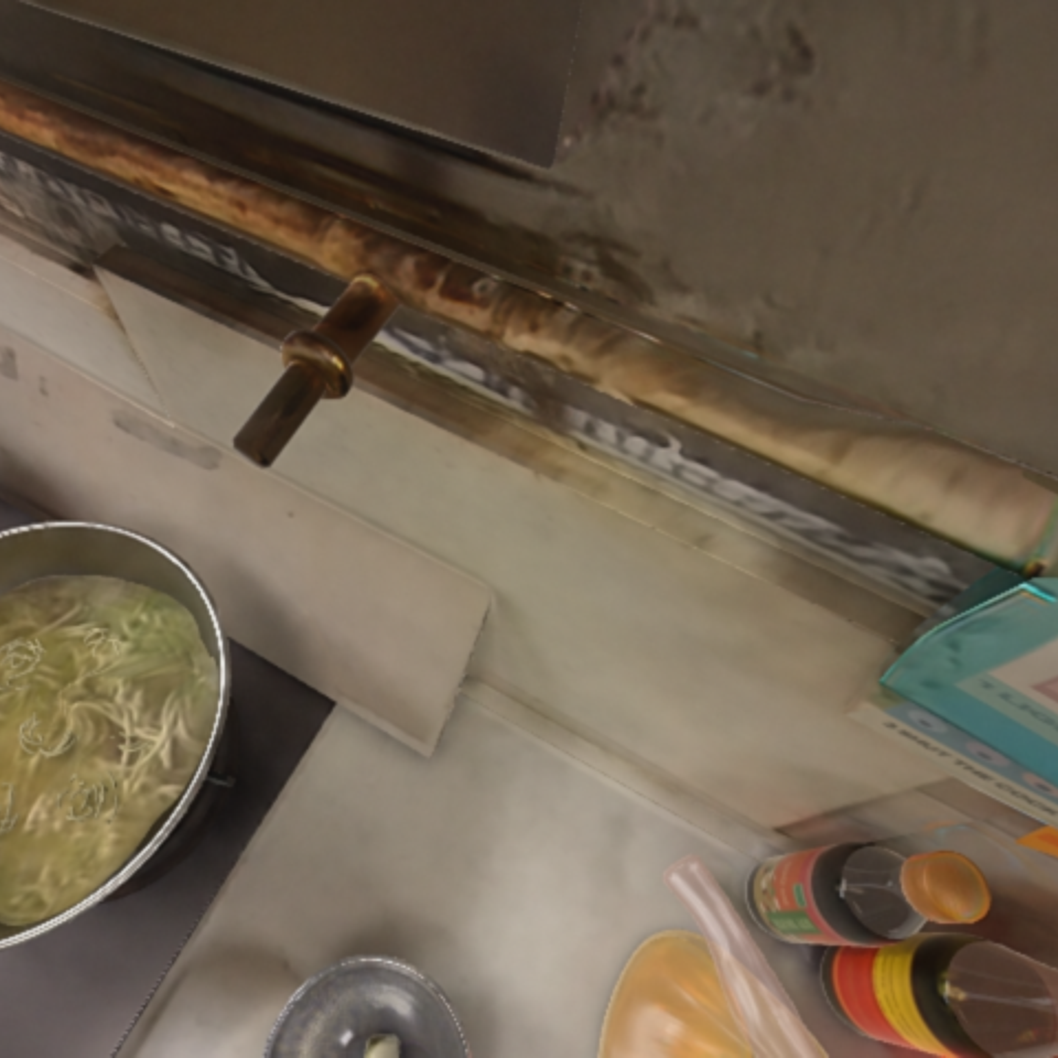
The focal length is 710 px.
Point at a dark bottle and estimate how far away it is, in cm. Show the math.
Location: (836, 880)
Edges: (836, 844), (836, 945)
Span in pixels = 945 − 844 = 101 px
True span ≈ 7.1 cm
Distance from the camera = focal length × true span ÷ span in pixels = 710 × 7.1 ÷ 101 = 49.9 cm
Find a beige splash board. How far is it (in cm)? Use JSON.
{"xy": [98, 450], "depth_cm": 63.9}
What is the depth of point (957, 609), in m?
0.289
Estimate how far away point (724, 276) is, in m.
0.251
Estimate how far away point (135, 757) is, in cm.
54.3
